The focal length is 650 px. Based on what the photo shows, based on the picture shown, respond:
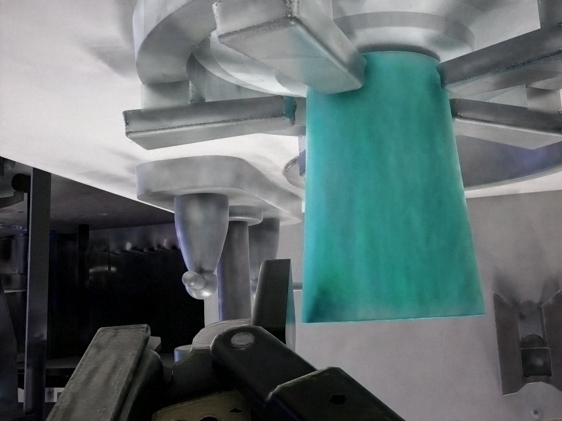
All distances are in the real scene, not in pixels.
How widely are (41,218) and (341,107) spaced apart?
4.654ft

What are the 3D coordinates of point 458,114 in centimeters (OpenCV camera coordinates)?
(5.2, -2.8, 18.9)

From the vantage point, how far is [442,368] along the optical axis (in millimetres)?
462

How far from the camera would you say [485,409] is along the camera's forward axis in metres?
0.450

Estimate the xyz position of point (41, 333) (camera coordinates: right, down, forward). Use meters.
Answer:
(-0.528, 0.271, 1.430)

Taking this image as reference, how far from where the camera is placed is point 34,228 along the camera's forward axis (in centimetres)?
145.9

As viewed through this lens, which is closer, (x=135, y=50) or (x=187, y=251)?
(x=135, y=50)

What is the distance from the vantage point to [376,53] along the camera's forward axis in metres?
0.164

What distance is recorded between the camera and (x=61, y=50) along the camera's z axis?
18.5 cm

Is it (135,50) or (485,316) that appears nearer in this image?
(135,50)

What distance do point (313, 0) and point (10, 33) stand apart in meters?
0.093

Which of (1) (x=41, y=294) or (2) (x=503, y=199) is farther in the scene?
(1) (x=41, y=294)

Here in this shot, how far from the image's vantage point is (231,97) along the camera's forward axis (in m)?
0.214

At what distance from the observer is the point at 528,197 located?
46.3 cm

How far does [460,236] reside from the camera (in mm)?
160

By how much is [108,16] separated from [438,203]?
96 mm

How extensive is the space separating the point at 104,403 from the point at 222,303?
0.912ft
